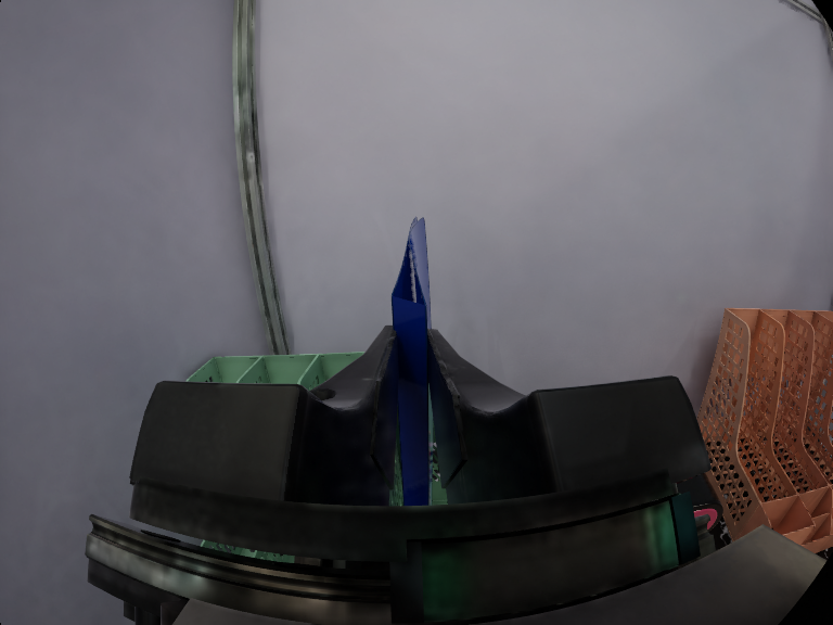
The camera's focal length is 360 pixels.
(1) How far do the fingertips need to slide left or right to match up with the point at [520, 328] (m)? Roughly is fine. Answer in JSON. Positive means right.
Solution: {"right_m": 0.17}
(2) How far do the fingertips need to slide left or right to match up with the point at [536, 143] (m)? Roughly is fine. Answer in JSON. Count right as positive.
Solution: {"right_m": 0.19}
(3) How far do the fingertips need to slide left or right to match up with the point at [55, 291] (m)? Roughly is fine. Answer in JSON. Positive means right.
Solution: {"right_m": -0.32}
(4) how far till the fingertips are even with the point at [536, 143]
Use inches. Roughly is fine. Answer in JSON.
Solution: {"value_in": 15}
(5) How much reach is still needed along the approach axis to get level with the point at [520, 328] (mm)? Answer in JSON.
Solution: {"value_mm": 223}
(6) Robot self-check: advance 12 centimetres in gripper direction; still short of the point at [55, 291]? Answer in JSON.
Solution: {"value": false}
